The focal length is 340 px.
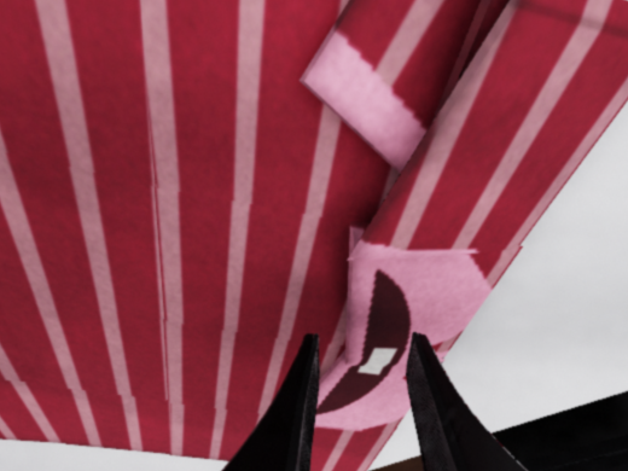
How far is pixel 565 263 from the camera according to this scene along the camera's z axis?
14.3 centimetres

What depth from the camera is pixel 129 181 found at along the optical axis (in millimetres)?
128

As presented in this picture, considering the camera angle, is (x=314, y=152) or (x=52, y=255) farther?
(x=52, y=255)

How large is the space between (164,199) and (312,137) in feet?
0.193

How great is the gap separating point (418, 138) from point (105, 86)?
0.313ft

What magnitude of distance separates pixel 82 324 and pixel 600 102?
8.67 inches

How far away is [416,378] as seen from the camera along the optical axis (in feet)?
0.379

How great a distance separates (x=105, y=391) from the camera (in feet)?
0.658

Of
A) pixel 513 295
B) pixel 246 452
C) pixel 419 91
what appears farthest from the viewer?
pixel 513 295

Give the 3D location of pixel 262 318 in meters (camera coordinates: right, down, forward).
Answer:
(-0.023, 0.040, 0.163)

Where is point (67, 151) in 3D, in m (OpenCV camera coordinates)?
(-0.080, -0.027, 0.124)

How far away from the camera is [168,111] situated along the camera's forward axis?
115 mm

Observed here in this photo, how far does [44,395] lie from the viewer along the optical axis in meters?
0.205

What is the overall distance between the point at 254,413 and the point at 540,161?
20.3 cm

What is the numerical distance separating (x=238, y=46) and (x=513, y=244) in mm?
118

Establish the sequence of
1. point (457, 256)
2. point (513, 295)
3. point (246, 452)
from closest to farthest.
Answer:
point (246, 452) → point (457, 256) → point (513, 295)

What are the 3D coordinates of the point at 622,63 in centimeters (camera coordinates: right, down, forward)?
(8.2, -4.5, 8.8)

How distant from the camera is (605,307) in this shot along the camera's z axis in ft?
0.512

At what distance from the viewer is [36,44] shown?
0.108m

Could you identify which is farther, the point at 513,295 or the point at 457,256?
the point at 513,295

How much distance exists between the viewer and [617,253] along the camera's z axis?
0.139 m

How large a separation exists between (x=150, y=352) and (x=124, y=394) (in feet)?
0.152

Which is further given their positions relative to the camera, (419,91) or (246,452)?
(419,91)
